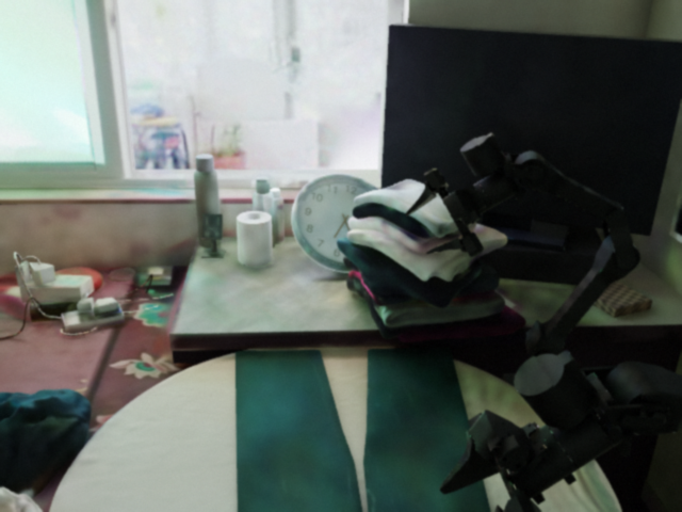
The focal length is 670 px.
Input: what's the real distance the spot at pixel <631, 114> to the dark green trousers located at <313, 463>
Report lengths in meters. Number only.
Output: 1.16
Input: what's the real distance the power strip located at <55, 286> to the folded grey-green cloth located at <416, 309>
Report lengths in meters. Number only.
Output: 0.98
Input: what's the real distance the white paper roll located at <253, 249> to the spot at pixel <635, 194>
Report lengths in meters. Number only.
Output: 1.04
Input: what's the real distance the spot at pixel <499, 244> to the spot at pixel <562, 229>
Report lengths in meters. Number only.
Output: 0.43
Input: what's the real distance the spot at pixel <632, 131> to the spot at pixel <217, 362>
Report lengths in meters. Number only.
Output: 1.17
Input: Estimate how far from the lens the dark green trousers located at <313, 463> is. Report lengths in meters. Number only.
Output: 1.23
